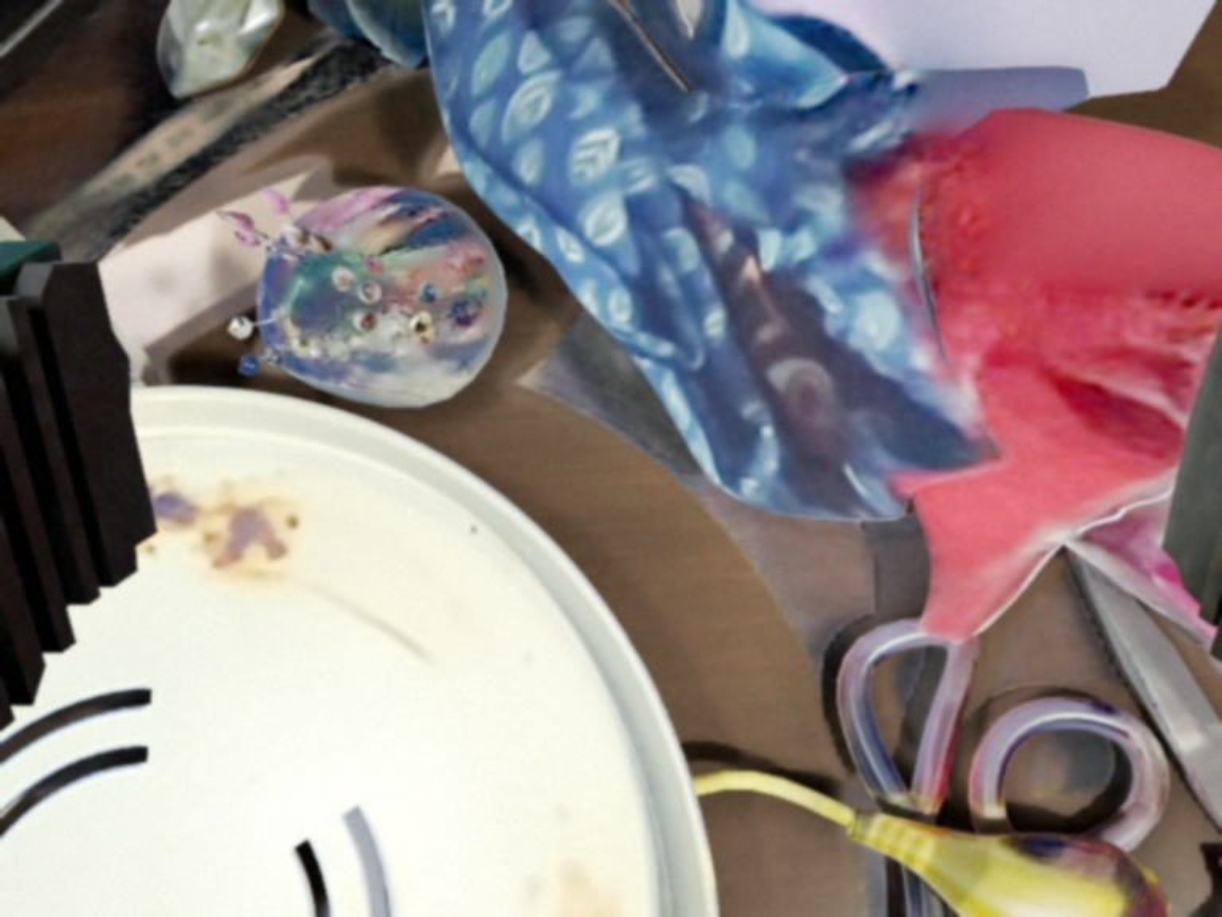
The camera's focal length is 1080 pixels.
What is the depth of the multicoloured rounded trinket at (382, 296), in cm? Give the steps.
Physical span ≈ 7.1 cm
Endpoints: (257, 296), (507, 296)
Span in pixels = 507 − 257 = 250 px
Distance from the camera = focal length × physical span ÷ span in pixels = 1080 × 7.1 ÷ 250 = 30.7 cm
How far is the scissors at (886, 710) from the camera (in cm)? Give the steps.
Physical span ≈ 3.3 cm
Endpoints: (837, 697), (959, 730)
Span in pixels = √((959 − 837)² + (730 − 697)²) = 126 px
Distance from the camera = focal length × physical span ÷ span in pixels = 1080 × 3.3 ÷ 126 = 28.3 cm
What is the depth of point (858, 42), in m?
0.271
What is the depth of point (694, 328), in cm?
28.9
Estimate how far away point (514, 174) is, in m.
0.300
